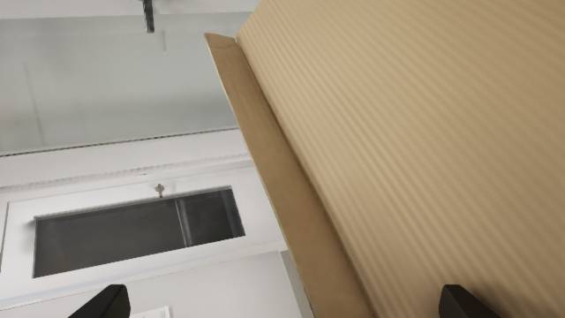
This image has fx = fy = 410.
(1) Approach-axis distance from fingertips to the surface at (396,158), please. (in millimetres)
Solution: About 48 mm, forward only.
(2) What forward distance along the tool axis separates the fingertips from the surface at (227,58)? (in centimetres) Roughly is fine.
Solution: About 16 cm along the axis.
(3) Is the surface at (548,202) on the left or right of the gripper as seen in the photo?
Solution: Hmm, right.
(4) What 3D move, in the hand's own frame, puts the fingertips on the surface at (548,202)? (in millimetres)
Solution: It's 71 mm to the right, 26 mm up and 8 mm forward.
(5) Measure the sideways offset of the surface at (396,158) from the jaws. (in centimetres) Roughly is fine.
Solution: 4 cm to the right, roughly.
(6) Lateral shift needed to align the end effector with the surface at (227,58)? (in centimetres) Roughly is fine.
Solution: It's 3 cm to the left.
